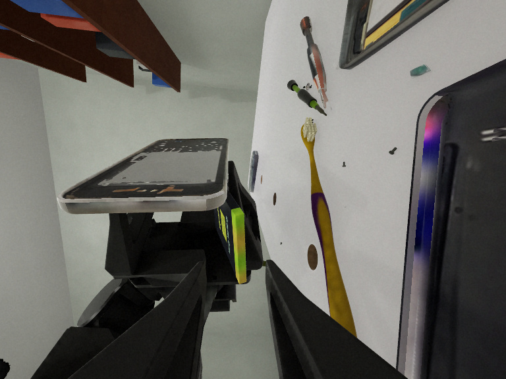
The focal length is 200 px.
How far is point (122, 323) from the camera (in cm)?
42.9
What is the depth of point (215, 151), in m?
0.156
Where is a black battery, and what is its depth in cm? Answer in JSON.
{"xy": [224, 225], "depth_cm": 13.2}
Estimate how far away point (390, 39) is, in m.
0.110
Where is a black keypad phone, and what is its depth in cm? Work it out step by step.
Pixel: (253, 161)
Edge pixels: (249, 191), (256, 150)
Apparent size = √((256 - 249)² + (191 - 150)²) = 42 px
Real size ≈ 12.5 cm
Depth = focal length × real size / apparent size = 200 × 12.5 / 42 = 59.5 cm
